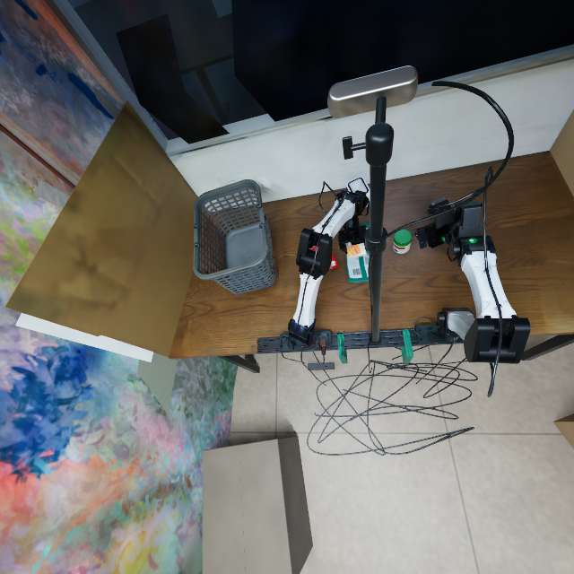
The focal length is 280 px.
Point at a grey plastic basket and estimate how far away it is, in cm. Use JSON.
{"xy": [241, 268], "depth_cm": 101.3}
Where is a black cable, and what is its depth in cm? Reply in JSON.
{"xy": [510, 138], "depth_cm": 28.8}
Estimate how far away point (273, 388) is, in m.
1.815
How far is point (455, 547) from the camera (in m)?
1.299
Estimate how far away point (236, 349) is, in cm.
119.1
